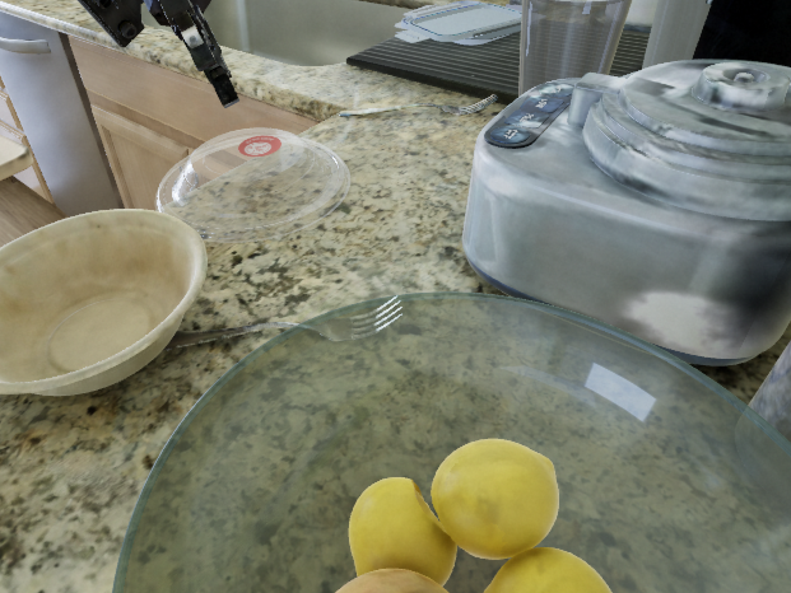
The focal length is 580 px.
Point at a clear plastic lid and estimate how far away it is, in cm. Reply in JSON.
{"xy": [293, 191], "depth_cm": 60.0}
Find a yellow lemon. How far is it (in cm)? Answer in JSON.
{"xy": [497, 504], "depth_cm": 26.3}
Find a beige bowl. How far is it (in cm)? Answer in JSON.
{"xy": [33, 307], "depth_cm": 50.3}
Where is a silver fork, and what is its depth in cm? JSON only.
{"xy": [192, 337], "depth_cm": 46.8}
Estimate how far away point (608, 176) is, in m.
0.387
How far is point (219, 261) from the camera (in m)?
0.554
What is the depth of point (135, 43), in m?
1.121
